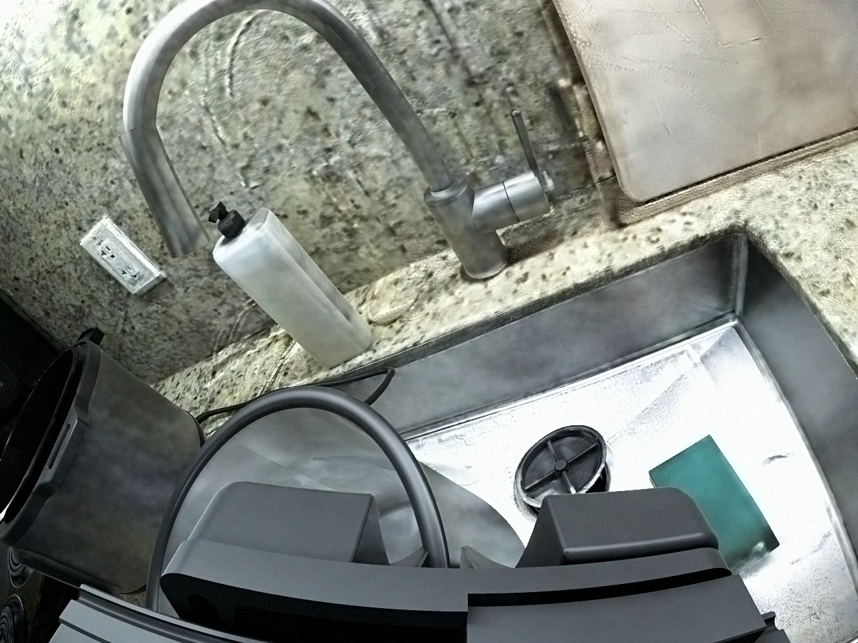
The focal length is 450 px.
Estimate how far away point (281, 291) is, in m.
0.392
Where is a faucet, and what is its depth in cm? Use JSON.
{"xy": [478, 224], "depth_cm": 40.5}
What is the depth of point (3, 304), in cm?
46.8
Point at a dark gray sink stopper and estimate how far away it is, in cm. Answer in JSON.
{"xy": [567, 452], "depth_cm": 44.0}
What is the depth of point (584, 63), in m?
0.327
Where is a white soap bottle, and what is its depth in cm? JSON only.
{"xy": [304, 317], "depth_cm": 41.7}
